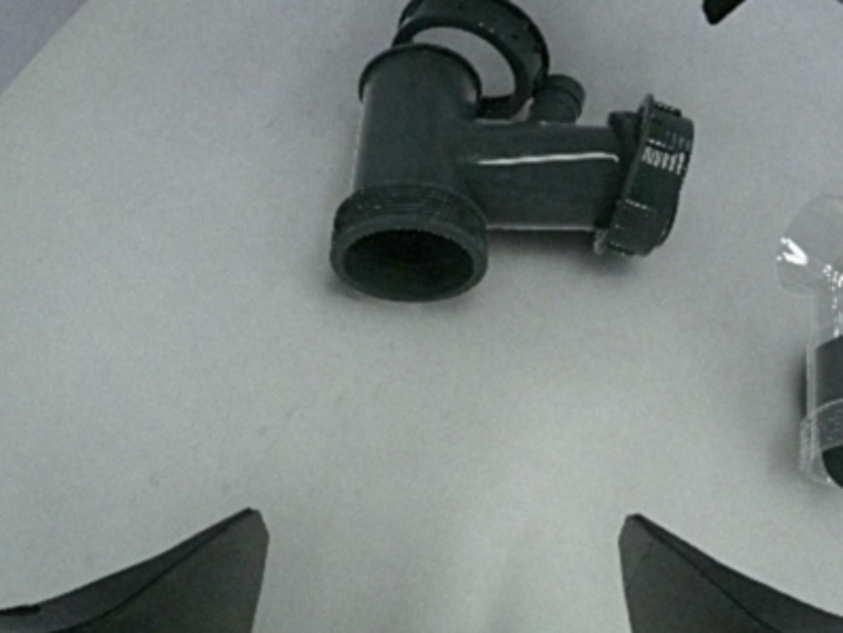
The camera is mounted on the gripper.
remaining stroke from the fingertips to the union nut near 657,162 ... 0.13 m
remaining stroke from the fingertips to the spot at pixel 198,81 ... 0.24 m
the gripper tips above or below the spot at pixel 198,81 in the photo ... Below
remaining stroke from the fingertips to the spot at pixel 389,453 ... 0.07 m
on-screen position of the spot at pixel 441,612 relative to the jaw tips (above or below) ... Below
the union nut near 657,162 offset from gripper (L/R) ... Right by 0.07 m
